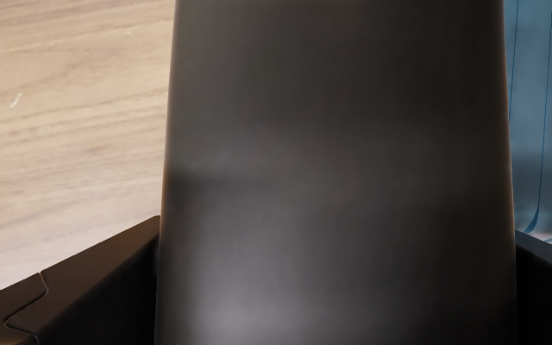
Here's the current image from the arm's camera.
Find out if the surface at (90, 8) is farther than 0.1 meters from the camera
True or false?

true

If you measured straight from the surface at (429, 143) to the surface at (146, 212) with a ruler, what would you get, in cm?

Around 19.4 centimeters, point to point.

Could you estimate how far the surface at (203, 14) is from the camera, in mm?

89 millimeters, roughly.

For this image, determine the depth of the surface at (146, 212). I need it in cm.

25.4 centimeters.

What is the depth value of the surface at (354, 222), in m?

Its depth is about 0.081 meters.

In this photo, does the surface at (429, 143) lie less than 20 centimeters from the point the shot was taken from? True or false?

true

